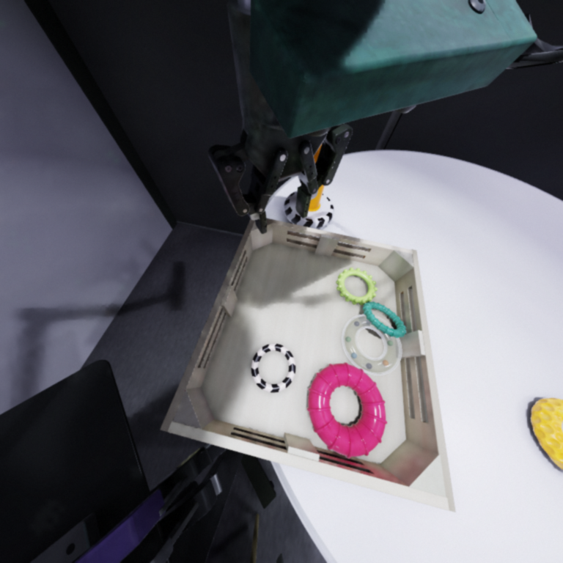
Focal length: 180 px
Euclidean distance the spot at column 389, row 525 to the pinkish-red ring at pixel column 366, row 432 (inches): 3.6
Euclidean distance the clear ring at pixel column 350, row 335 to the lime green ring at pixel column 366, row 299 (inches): 2.9
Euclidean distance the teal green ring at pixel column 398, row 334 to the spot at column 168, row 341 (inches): 56.0
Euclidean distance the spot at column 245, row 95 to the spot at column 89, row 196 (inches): 55.5
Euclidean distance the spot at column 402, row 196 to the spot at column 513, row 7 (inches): 16.4
